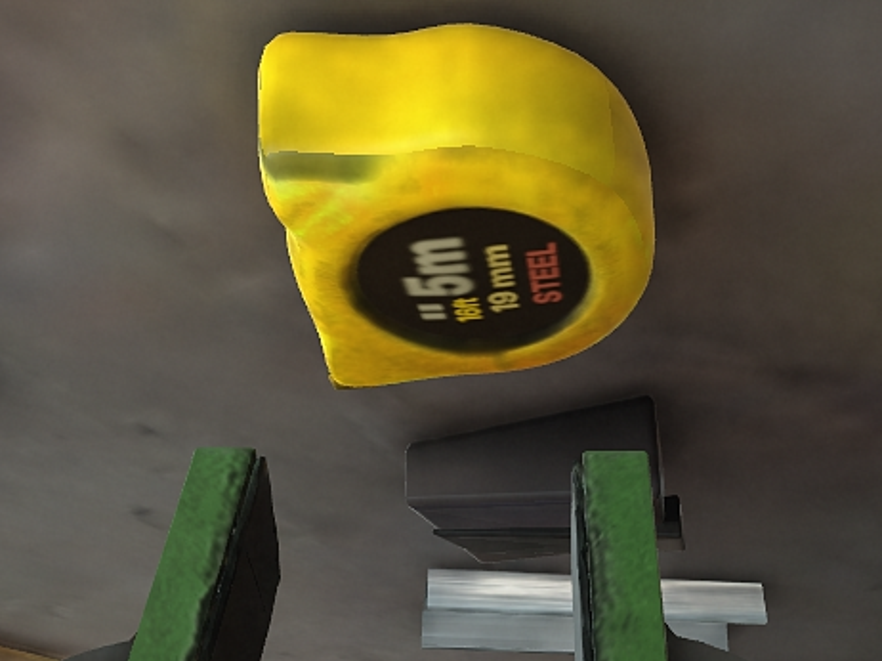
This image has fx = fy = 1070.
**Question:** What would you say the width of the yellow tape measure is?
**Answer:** 0.063 m wide.

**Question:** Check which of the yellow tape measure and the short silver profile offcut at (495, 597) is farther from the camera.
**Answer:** The short silver profile offcut.

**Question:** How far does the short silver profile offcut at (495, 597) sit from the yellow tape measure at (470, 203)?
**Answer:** They're about 0.241 m apart.

